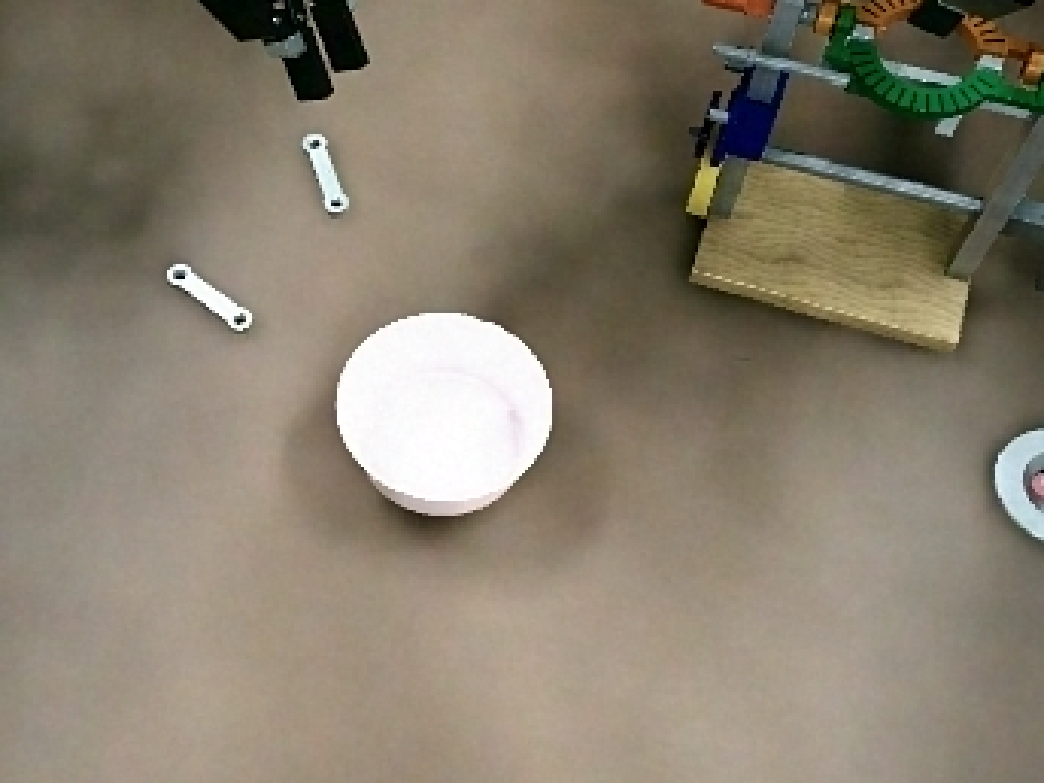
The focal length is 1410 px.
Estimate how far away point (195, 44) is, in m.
0.987
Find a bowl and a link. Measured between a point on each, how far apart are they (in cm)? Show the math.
Bowl: pixel (402, 414), depth ≈ 83.3 cm
Link: pixel (235, 311), depth ≈ 87.0 cm
Gap across the image ≈ 12.0 cm
Depth gap = 87.0 - 83.3 = 3.7 cm
Distance = sqrt(gap across the image^2 + depth gap^2) = sqrt(12.0^2 + 3.7^2) = 12.6 cm
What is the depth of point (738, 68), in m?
0.808
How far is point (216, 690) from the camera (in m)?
0.760
